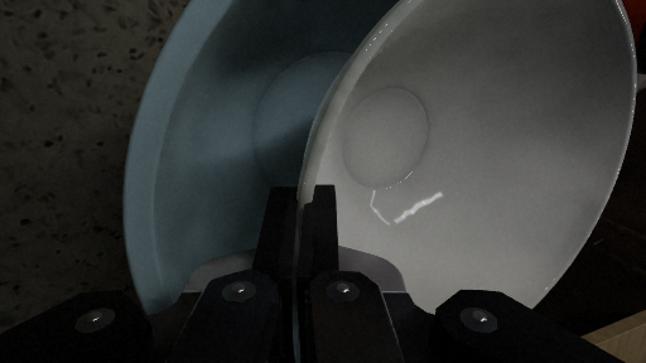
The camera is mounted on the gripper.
What is the depth value of the spot at pixel (482, 115) in inches? Leave out the unit.

6.8

Given the spot at pixel (593, 109) and the spot at pixel (205, 33), return the one closer to the camera.

spot at pixel (205, 33)

Would you say the spot at pixel (348, 188) lies more than 10 inches from where the camera is? Return a boolean.

false

Depth of the spot at pixel (487, 29) from the viewer in inches? Leave out the unit.

5.5

How much distance separates the camera from the spot at pixel (371, 183) in inches? Leave out the unit.

6.9

How far from the camera would you say the spot at pixel (454, 144) is in inches? Leave out the unit.

7.1

